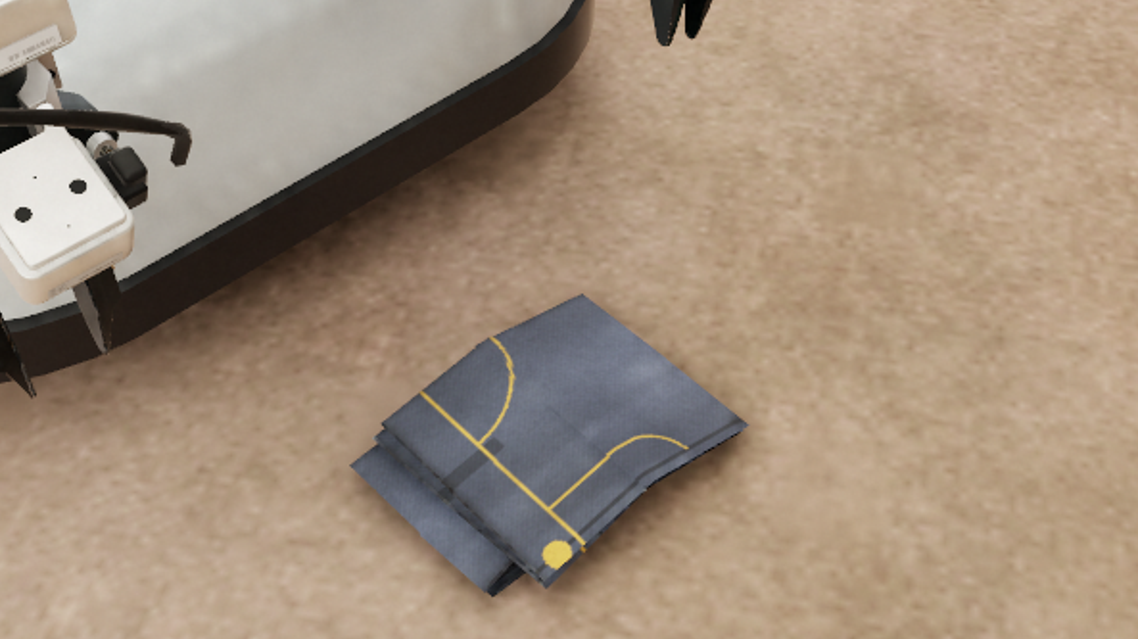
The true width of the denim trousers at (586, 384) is 0.185 metres.
